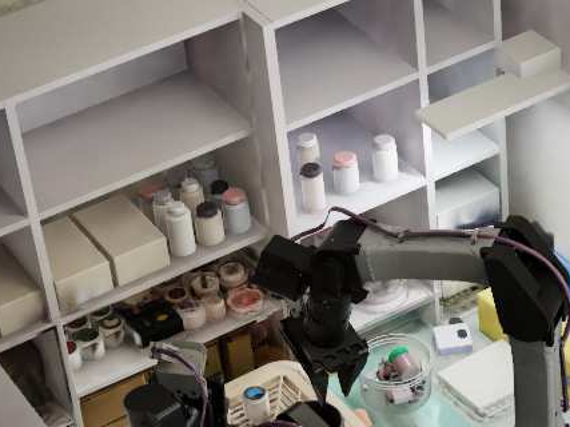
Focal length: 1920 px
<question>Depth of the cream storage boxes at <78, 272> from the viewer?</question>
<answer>2.59 meters</answer>
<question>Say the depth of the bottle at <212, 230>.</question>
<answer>2.67 meters</answer>
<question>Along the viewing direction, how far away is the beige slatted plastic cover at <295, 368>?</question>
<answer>2.74 meters</answer>
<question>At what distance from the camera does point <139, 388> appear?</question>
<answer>2.35 meters</answer>
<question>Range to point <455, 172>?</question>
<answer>2.88 meters</answer>
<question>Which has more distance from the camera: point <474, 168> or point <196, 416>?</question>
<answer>Point <474, 168></answer>
